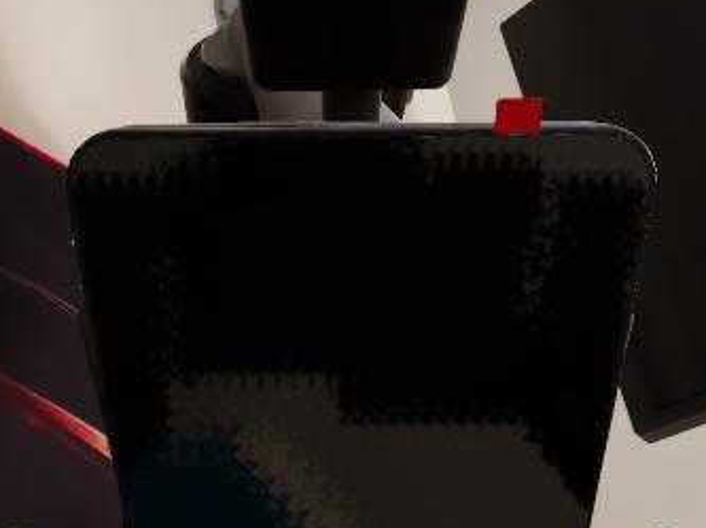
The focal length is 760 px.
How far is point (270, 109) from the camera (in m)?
0.231
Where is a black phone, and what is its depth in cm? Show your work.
Location: (274, 399)
Endpoints: (118, 490), (604, 453)
Size in the image = sqrt((604 - 118)^2 + (490 - 453)^2) = 487 px
Physical size: about 7.4 cm
Depth = focal length * physical size / size in the image = 760 * 7.4 / 487 = 11.5 cm
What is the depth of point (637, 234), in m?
0.096
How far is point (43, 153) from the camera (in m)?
0.366
